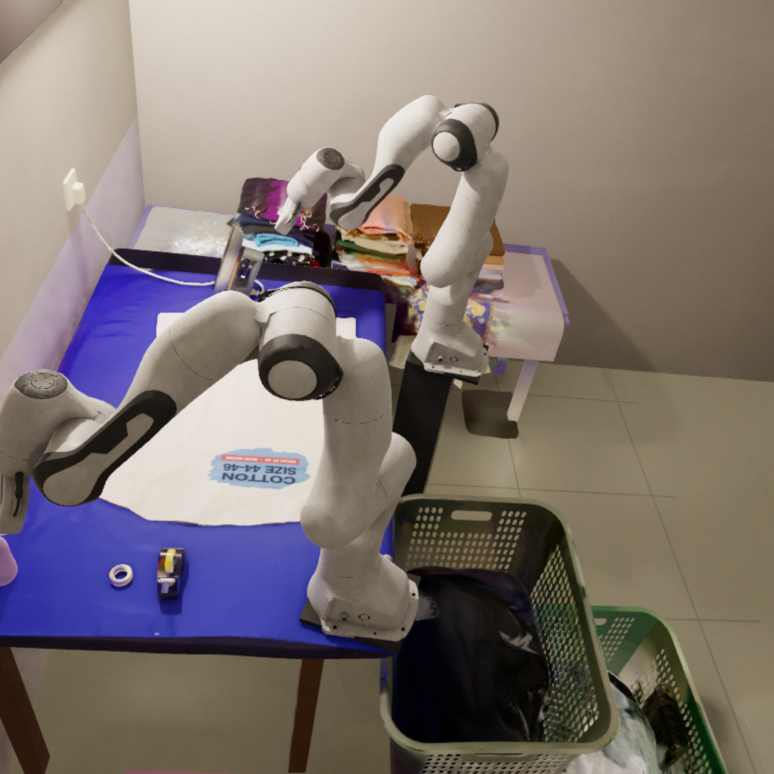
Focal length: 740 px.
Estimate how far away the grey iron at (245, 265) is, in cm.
214.4
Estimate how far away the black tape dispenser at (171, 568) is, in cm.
139.3
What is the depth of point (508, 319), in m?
2.518
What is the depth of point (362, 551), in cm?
133.3
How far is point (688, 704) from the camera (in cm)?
196.1
